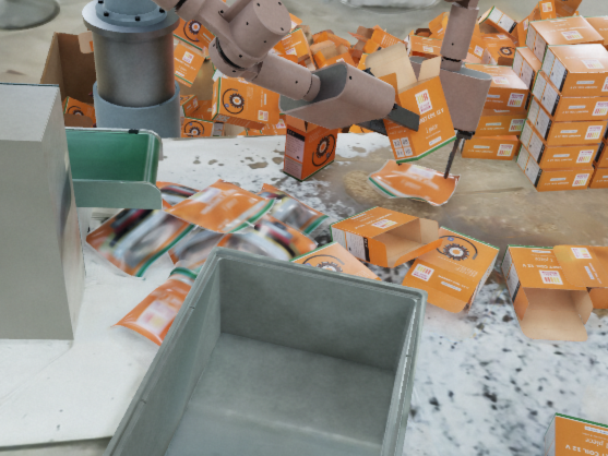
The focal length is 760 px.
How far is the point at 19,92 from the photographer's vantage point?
947mm

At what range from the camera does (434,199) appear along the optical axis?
1400 millimetres

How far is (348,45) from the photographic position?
8.383 ft

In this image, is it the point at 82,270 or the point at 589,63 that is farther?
the point at 589,63

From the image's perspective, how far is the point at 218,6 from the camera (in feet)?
3.17

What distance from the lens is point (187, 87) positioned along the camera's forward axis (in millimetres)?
2911

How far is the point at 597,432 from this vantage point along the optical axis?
96.0 centimetres

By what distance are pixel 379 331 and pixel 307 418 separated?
15.6 cm

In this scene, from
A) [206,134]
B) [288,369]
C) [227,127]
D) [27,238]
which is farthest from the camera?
[227,127]

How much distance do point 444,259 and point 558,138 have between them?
383 millimetres

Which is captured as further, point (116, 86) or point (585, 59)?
point (116, 86)

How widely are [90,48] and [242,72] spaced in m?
1.71

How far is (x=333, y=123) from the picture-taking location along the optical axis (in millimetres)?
1162

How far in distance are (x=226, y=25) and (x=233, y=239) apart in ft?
1.21

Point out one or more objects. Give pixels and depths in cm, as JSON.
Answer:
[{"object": "orange packet", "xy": [403, 187], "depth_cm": 140.5}]

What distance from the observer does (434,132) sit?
1.23 meters

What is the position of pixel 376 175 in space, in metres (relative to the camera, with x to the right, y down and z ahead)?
(0.132, -0.096, 1.405)

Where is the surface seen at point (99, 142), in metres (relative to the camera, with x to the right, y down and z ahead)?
(-0.325, -0.135, 1.215)
